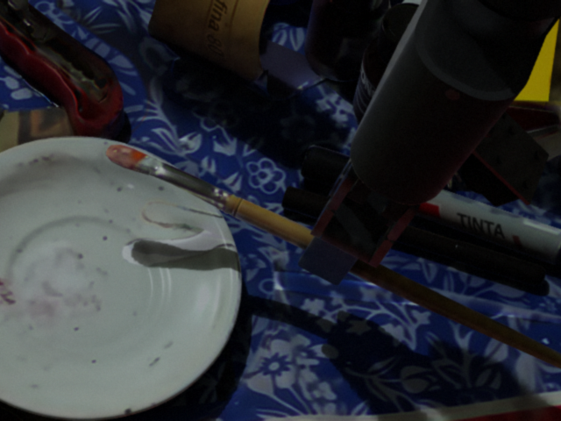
1. What's the distance to the red utility knife at column 46, row 49 from the camera position (mm)? Answer in JSON.
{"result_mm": 786}
2. What's the distance to the spot at pixel column 449, row 217 from the camera position (mm)? Answer in JSON.
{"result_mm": 765}
3. Can you tell how far the thin black marker at column 507, row 264 is from the camera (mm)? Answer in JSON.
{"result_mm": 757}
4. What distance is the thick white marker at column 550, row 248 from the camera at (mm)? Answer in JSON.
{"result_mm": 758}
5. Estimate, in the real 3D scene, the distance from the thick white marker at column 550, row 248 to the slim black cylinder at column 294, row 196. In mm, please. Answer in JSON.
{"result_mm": 132}
6. Compute the depth of the spot at pixel column 37, row 273 in camera coordinates. In mm, please. Answer in JSON.
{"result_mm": 726}
